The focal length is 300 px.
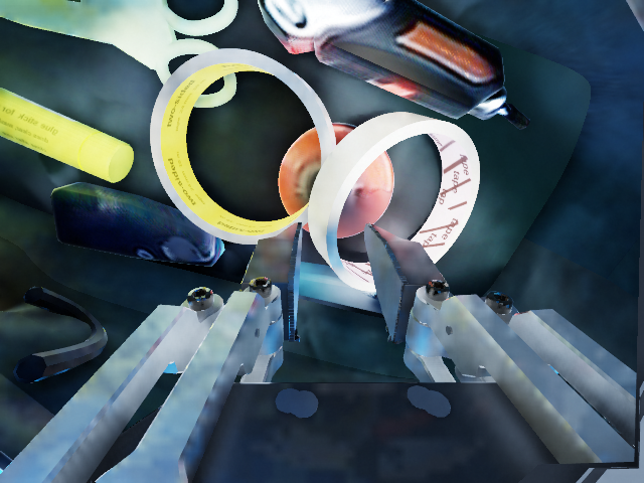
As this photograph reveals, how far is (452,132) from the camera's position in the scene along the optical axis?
0.138m

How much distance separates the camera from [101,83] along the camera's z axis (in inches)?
6.62

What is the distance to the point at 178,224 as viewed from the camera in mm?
180

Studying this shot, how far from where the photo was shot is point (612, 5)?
0.120 metres

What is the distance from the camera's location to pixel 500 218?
0.650ft

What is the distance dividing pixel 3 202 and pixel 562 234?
0.353m

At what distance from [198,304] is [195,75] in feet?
0.410

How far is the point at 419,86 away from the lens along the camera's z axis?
145mm

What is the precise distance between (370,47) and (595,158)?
141mm

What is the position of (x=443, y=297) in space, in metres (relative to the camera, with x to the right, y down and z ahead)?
(0.028, 0.013, 0.069)

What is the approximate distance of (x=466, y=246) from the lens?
8.15 inches

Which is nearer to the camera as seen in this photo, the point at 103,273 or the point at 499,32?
the point at 499,32

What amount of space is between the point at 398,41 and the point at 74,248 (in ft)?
0.765

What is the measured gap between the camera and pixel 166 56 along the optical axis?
15.7 cm

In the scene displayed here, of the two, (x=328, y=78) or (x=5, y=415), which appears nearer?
(x=5, y=415)

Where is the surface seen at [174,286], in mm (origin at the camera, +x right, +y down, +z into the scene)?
(-102, 31, 205)

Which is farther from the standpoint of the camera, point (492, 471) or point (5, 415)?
point (5, 415)

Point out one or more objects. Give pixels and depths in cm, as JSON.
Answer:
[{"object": "yellow glue stick", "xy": [47, 135], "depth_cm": 15.7}, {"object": "white tape roll", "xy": [340, 179], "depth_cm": 12.8}]
